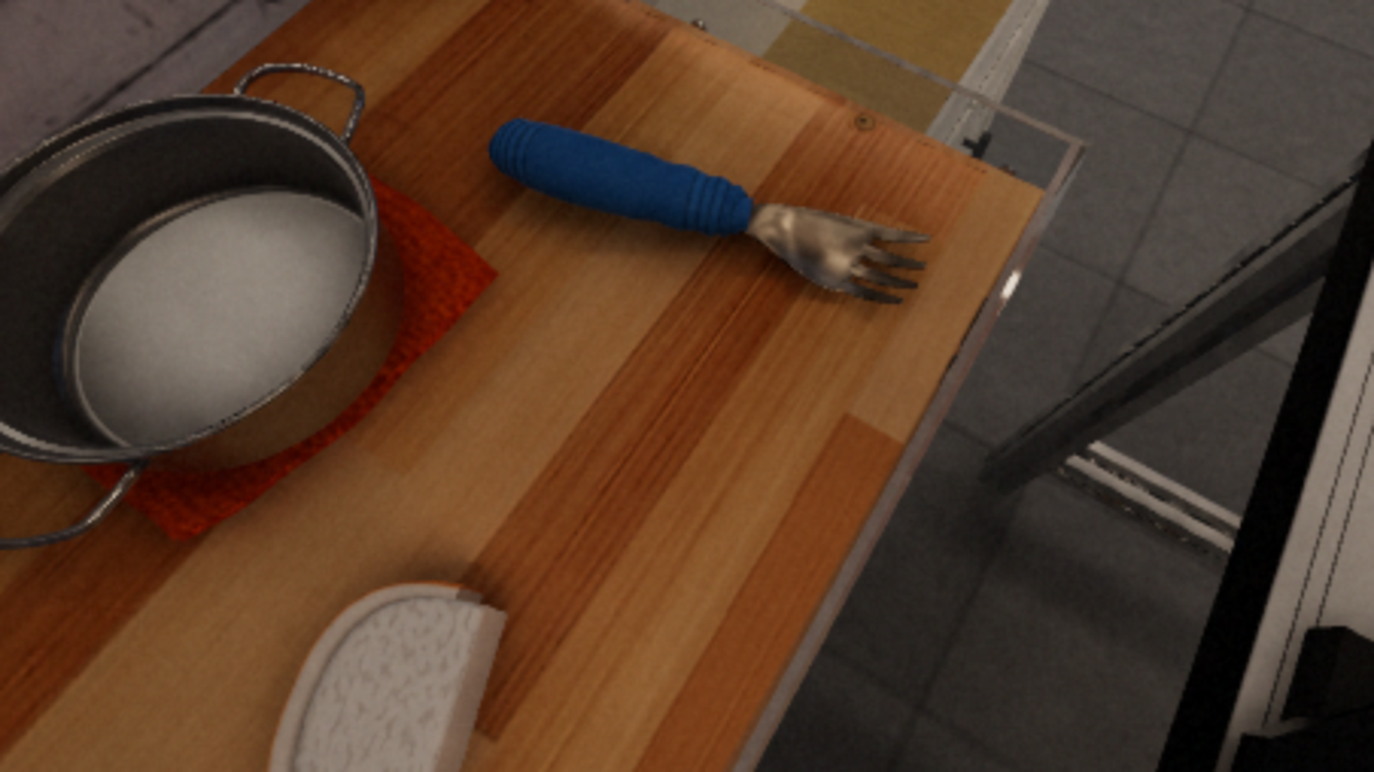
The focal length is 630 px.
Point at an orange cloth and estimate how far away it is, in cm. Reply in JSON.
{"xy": [427, 308], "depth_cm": 18.6}
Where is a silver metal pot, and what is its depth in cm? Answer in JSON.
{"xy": [275, 275], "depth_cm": 18.6}
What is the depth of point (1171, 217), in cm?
88.9
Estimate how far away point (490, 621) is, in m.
0.151
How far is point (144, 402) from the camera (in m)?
0.171
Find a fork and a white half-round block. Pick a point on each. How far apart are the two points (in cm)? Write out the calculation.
Fork: at (810, 235), depth ~ 19.9 cm
White half-round block: at (390, 752), depth ~ 13.4 cm
Gap in the image plane ~ 16.0 cm
Depth gap = 19.9 - 13.4 = 6.5 cm
Distance = sqrt(gap in the image plane**2 + depth gap**2) = sqrt(16.0**2 + 6.5**2) = 17.3 cm
